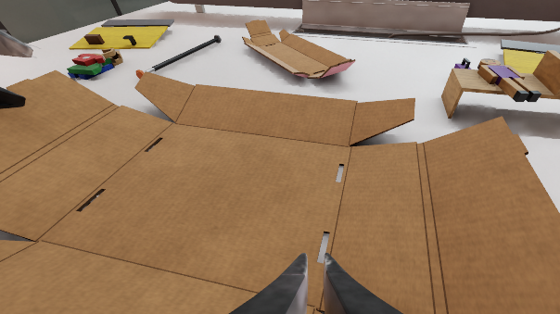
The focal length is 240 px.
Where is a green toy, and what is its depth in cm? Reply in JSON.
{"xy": [76, 69], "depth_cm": 36.6}
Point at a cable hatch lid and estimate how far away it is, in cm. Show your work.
Position in the image: (365, 19)
Edges: (302, 13), (465, 20)
Size in pixels = √((465 - 302)² + (20 - 13)²) = 163 px
Actual size ≈ 37.1 cm
Distance = focal length × actual size / size in pixels = 240 × 37.1 / 163 = 54.6 cm
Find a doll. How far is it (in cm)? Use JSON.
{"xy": [502, 78], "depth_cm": 26.1}
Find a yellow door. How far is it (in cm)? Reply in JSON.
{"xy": [143, 31], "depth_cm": 51.7}
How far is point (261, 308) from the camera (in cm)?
6.3
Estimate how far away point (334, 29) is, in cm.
58.3
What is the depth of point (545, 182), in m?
0.217
